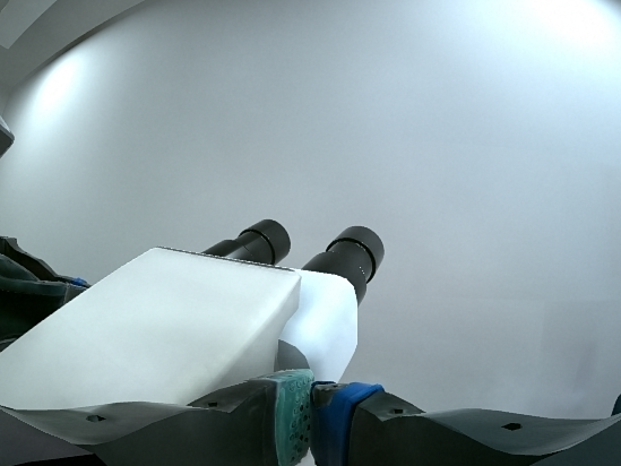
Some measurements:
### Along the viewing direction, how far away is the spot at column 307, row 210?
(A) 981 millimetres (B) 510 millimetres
(A)

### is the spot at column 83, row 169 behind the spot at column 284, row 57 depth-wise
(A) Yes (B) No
(A)

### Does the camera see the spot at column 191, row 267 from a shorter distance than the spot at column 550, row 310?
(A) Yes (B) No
(A)

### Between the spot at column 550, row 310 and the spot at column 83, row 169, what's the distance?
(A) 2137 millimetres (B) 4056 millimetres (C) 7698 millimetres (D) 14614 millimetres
(A)

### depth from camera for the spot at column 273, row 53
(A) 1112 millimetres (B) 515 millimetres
(A)

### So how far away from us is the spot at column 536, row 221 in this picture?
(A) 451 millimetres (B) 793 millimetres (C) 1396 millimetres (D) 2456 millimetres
(B)

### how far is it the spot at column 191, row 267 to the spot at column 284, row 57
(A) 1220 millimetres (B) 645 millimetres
(A)

